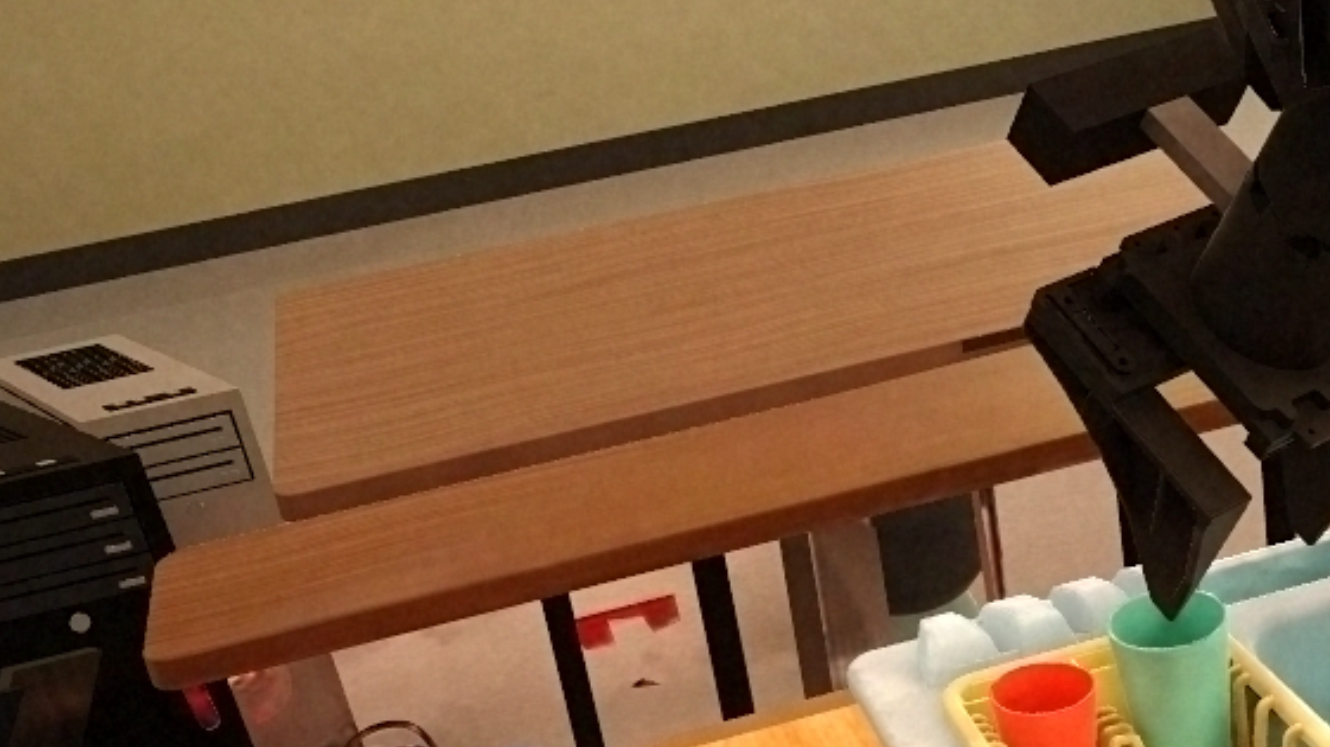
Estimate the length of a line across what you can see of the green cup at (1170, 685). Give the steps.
True size ≈ 4.5 cm
Edges: (1121, 687), (1230, 684)
Apparent size = √((1230 - 1121)² + (687 - 684)²) = 109 px
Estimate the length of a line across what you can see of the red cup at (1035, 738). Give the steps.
True size ≈ 3.8 cm
Edges: (1000, 738), (1094, 738)
Apparent size = 1094 - 1000 = 94 px
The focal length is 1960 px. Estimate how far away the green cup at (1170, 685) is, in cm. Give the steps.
Distance = focal length × true size / apparent size = 1960 × 4.5 / 109 = 80.9 cm
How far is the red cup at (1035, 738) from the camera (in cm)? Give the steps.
Distance = focal length × true size / apparent size = 1960 × 3.8 / 94 = 79.2 cm
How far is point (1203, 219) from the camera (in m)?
0.701
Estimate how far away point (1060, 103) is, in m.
0.658
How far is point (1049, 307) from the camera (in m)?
0.669
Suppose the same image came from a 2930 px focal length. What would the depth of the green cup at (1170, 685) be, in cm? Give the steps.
Distance = focal length × true size / apparent size = 2930 × 4.5 / 109 = 121.0 cm
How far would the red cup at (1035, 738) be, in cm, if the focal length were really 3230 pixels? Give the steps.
Distance = focal length × true size / apparent size = 3230 × 3.8 / 94 = 130.6 cm
